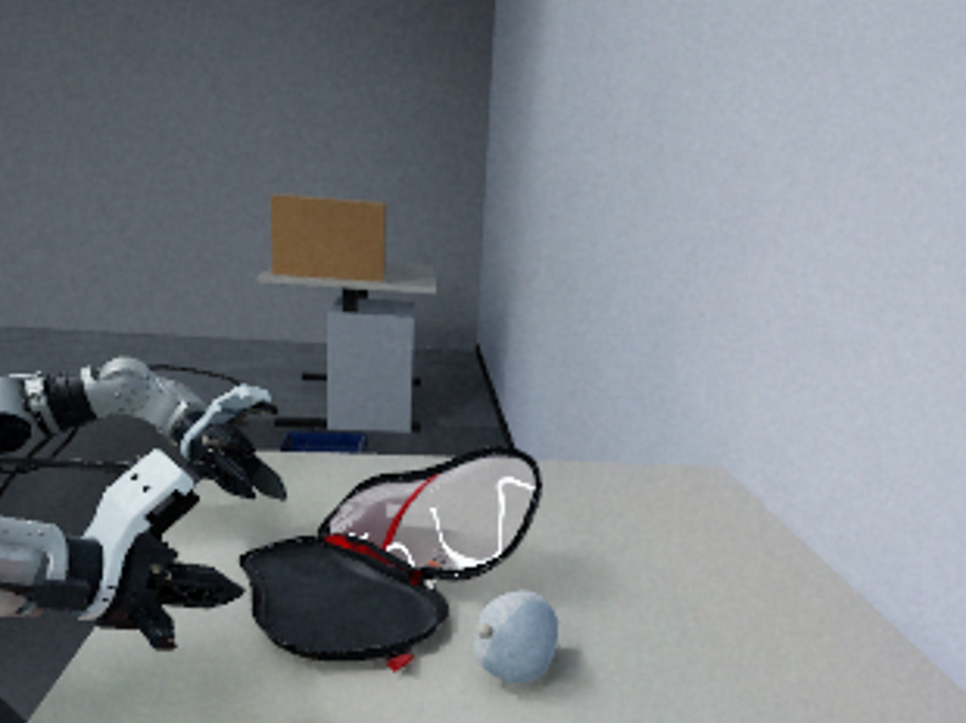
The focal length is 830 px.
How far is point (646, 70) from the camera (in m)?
1.902
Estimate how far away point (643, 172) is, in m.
1.910
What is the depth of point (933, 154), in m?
0.896
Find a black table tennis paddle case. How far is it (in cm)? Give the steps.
Position in the image: (313, 581)
Opposite edges: (272, 641), (541, 477)
Apparent size = sqrt((541 - 272)**2 + (641 - 477)**2) = 315 px
Real size ~ 32.4 cm
Depth = focal length * real size / apparent size = 830 * 32.4 / 315 = 85.4 cm
